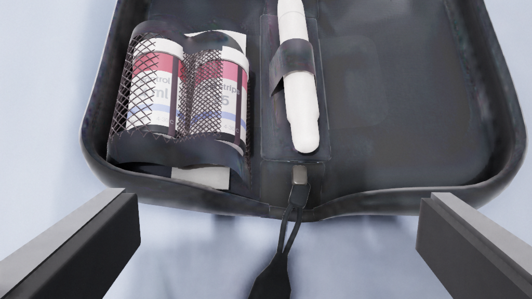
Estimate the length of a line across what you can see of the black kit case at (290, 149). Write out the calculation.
Real span ≈ 18.0 cm
Edges: (81, 149), (527, 149)
Span in the image = 527 - 81 = 446 px
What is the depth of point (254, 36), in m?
0.214
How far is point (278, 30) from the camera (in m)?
0.217
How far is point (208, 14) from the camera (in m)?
0.220
